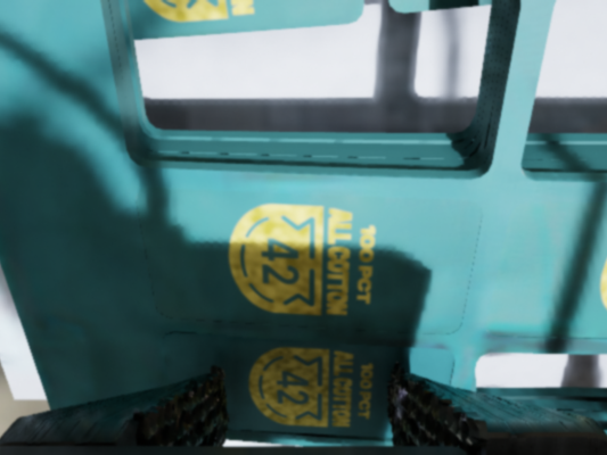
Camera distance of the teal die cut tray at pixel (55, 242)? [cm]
14.6 cm
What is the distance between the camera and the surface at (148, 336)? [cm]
16.1 cm
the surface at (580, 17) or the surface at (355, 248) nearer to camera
the surface at (355, 248)
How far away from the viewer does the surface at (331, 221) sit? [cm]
13.5 cm
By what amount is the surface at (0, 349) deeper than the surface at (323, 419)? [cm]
6.7 cm
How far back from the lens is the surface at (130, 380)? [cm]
17.2 cm
